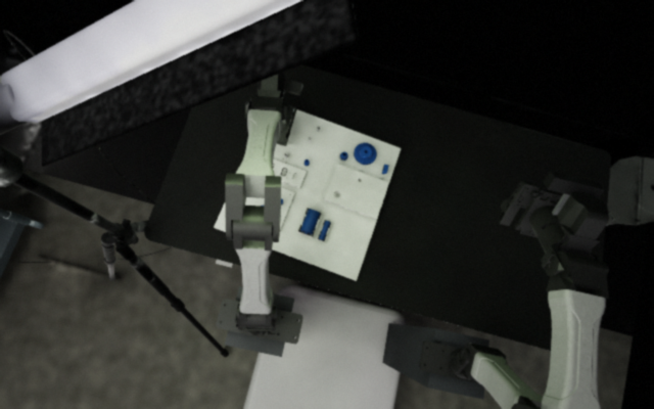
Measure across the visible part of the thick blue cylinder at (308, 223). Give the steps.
Actual size ≈ 6.3 cm
Endpoints: (305, 234), (314, 210)
Size in the image = sqrt((314 - 305)^2 + (234 - 210)^2) = 26 px
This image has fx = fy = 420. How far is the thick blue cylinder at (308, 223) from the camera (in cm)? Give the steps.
Depth = focal length * actual size / size in the image = 420 * 6.3 / 26 = 101.8 cm
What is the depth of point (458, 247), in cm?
110.6
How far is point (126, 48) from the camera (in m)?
0.356
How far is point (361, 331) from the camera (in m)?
1.536
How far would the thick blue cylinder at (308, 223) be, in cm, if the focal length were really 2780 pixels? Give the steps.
Depth = focal length * actual size / size in the image = 2780 * 6.3 / 26 = 673.6 cm
